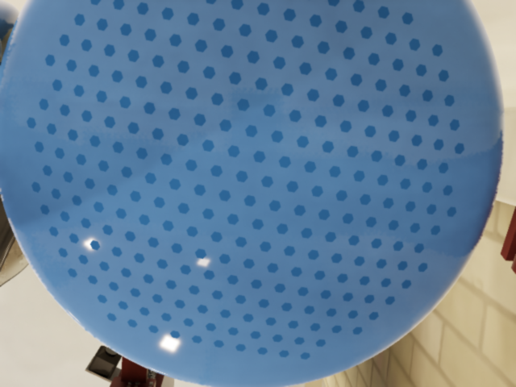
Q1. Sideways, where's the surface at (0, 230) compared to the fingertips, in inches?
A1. Looks like 5.0 inches left.

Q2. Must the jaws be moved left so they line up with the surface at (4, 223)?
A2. yes

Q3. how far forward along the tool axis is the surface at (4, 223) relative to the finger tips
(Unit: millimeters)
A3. About 146 millimeters.

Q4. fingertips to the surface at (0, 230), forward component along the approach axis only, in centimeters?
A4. 14.5 centimeters forward.

